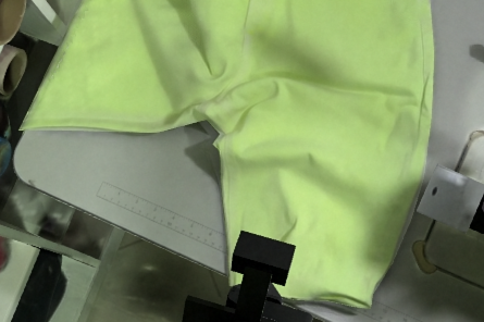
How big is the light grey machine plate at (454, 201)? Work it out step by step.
Real size ≈ 6.4 cm
Edges: (426, 187), (476, 209)
Size in pixels = √((476 - 426)² + (209 - 187)²) = 55 px
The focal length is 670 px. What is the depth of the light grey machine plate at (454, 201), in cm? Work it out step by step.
Distance from the camera = focal length × real size / size in pixels = 670 × 6.4 / 55 = 78.0 cm
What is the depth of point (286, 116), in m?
0.83
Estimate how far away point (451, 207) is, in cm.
81.3
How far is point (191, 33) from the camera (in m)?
0.84
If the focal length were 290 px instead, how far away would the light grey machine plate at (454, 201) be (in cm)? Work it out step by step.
Distance from the camera = focal length × real size / size in pixels = 290 × 6.4 / 55 = 33.7 cm
